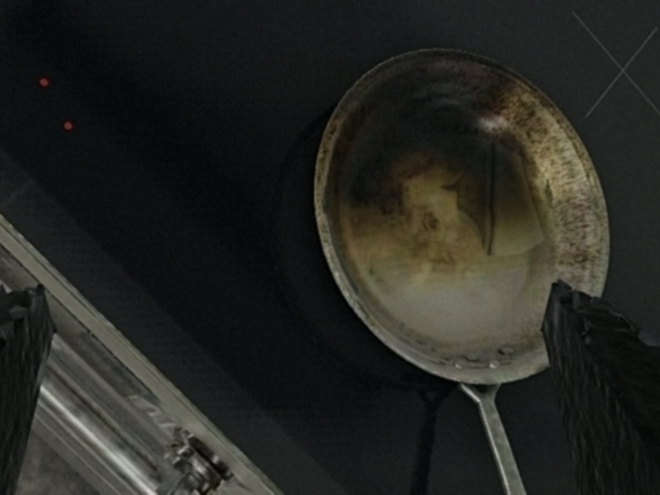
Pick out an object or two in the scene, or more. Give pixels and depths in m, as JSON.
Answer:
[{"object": "range knob", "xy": [211, 472], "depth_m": 0.505}, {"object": "pan", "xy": [484, 195], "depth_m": 0.566}]

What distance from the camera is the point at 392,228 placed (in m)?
0.532

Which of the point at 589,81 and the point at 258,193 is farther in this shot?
the point at 589,81

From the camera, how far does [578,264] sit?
22.10 inches

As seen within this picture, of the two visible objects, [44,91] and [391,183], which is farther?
[391,183]

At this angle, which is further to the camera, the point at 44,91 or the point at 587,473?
the point at 44,91

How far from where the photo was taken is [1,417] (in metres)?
0.097

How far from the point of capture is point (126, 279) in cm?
46.0

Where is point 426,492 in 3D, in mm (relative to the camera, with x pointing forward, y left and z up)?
(505, -56, -143)

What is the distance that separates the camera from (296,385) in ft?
1.595

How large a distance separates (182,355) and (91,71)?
6.48 inches

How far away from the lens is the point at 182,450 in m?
0.506

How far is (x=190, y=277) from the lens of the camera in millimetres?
474

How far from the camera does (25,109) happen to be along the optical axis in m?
0.457

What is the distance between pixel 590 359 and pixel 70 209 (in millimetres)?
395

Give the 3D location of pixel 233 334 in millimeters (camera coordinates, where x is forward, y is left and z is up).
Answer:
(478, 54, -48)

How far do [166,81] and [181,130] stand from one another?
2.9 centimetres

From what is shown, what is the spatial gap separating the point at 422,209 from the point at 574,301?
43.9 cm
